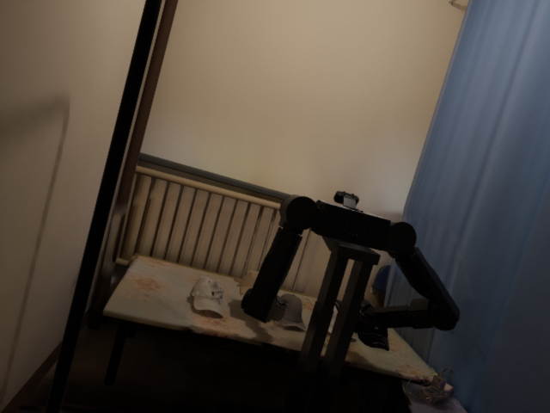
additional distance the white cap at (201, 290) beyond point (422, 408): 31 cm
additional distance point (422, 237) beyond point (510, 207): 57 cm
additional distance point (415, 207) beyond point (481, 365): 74 cm
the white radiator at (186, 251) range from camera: 285 cm
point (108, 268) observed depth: 274 cm
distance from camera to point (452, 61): 268 cm
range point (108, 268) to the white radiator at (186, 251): 46 cm
